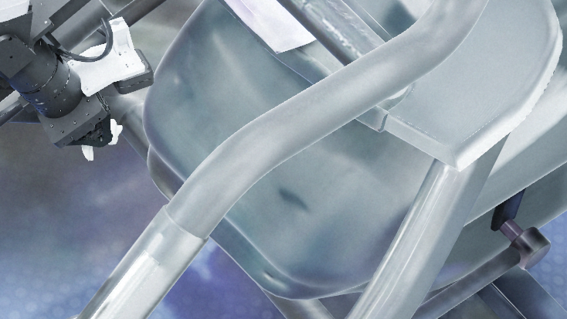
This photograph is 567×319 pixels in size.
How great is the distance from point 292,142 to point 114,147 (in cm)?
161.3

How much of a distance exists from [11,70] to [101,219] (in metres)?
1.160

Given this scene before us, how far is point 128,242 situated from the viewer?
8.160 ft

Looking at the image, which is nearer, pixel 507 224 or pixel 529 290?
pixel 507 224

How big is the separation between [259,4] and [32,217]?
3.685 feet

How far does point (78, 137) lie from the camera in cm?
147.6

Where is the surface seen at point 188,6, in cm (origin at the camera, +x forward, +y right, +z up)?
(284.8, -19.2, 31.0)

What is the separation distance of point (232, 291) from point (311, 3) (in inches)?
52.40

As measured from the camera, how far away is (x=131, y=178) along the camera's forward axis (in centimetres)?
257.3

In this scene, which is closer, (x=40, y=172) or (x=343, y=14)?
(x=343, y=14)

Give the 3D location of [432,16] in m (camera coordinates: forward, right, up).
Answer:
(1.095, 0.116, 0.111)

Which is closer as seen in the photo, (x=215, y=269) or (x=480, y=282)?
(x=480, y=282)

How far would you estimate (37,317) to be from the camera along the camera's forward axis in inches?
93.43

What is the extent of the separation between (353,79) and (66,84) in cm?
48.1

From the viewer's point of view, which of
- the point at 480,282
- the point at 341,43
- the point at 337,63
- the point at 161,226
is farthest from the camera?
the point at 480,282

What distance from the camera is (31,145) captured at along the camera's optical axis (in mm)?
2585

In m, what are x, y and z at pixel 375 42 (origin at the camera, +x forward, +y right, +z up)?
(1.167, 0.076, 0.097)

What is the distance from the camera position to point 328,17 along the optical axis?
1.175 meters

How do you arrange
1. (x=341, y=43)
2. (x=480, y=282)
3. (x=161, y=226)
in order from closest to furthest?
(x=161, y=226), (x=341, y=43), (x=480, y=282)

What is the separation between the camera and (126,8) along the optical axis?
1853 mm

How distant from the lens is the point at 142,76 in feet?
4.870

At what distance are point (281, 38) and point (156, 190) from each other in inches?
44.64

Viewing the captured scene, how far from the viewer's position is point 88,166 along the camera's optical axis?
257.5cm
